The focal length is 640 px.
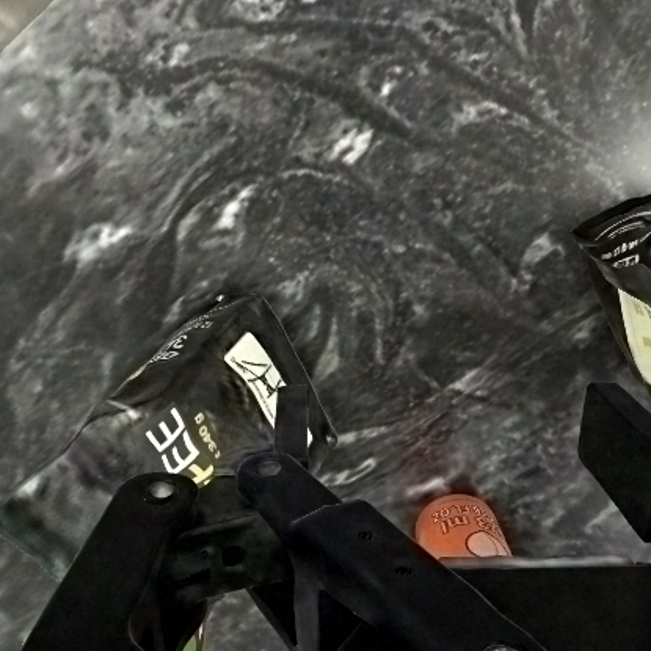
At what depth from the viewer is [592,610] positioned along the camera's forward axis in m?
0.09

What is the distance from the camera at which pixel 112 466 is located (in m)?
0.35

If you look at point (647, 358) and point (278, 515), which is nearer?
point (278, 515)

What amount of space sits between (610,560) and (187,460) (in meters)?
0.29

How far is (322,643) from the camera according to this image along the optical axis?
97 mm

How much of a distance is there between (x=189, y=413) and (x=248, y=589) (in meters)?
0.24

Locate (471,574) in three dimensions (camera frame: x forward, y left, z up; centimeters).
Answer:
(9.2, -2.1, -3.6)

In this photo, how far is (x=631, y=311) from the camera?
428 millimetres

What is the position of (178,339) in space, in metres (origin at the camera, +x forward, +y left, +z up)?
(0.401, 0.092, -0.009)

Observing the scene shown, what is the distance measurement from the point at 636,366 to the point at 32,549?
1.340 feet

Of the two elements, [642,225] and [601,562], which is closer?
[601,562]

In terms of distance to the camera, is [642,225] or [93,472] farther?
[642,225]

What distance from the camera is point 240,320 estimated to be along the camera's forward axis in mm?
411

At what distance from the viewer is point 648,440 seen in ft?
0.44

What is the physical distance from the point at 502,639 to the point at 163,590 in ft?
0.21

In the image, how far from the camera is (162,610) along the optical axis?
0.11 m

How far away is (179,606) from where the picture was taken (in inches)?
4.40
